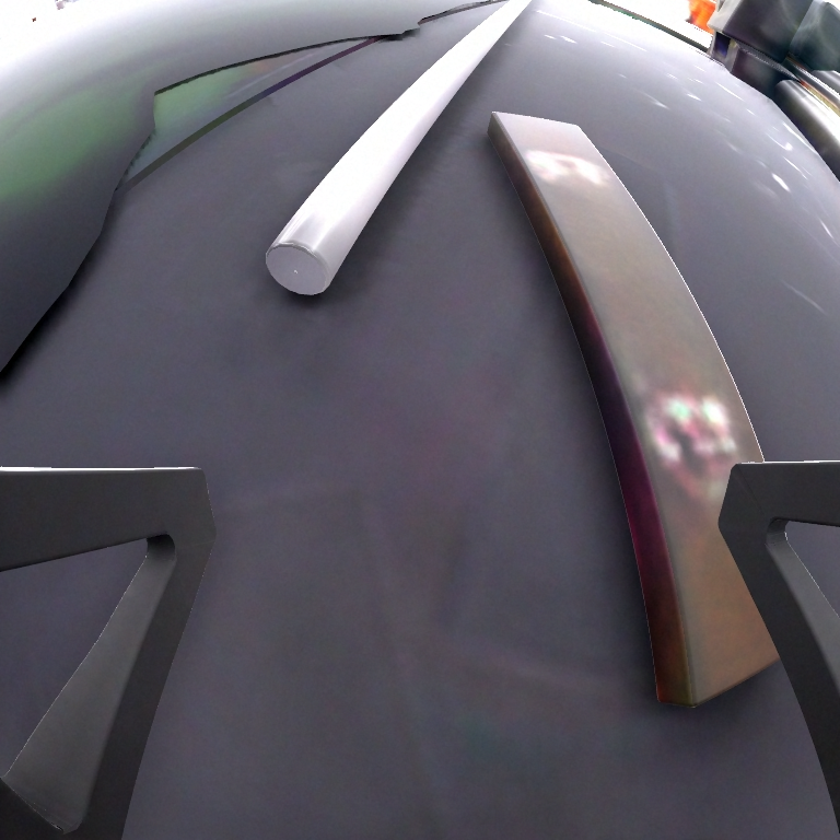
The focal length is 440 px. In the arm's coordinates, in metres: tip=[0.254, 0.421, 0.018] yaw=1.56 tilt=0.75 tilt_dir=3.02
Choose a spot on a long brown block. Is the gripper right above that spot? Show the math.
Long brown block: at (676, 413)
Spot straight below the gripper: (451, 545)
Offset right in the image ≈ 0.065 m
Offset up in the image ≈ 0.032 m
Image right, in the arm's axes = (cos(yaw), sin(yaw)) = (cos(1.56), sin(1.56)) = (0.011, 1.000)
Image up, in the arm's axes = (-sin(yaw), cos(yaw)) = (-1.000, 0.011)
Move = offset right × image right + offset up × image up = 0.065 × (0.011, 1.000) + 0.032 × (-1.000, 0.011) = (-0.031, 0.065) m
Target = tip + move = (0.254, 0.421) + (-0.031, 0.065) = (0.223, 0.486) m
Distance to move = √((-0.031)² + 0.065²) = 0.072 m
Lined up (within 0.02 m)? 0.072 ≥ 0.02, so no
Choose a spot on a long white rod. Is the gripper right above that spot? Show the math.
Long white rod: at (339, 202)
Spot straight below the gripper: (451, 545)
Offset right in the image ≈ -0.036 m
Offset up in the image ≈ 0.099 m
Image right, in the arm's axes = (cos(yaw), sin(yaw)) = (cos(1.56), sin(1.56)) = (0.011, 1.000)
Image up, in the arm's axes = (-sin(yaw), cos(yaw)) = (-1.000, 0.011)
Move = offset right × image right + offset up × image up = -0.036 × (0.011, 1.000) + 0.099 × (-1.000, 0.011) = (-0.099, -0.035) m
Target = tip + move = (0.254, 0.421) + (-0.099, -0.035) = (0.155, 0.386) m
Distance to move = √((-0.099)² + (-0.035)²) = 0.105 m
Lined up (within 0.02 m)? 0.105 ≥ 0.02, so no
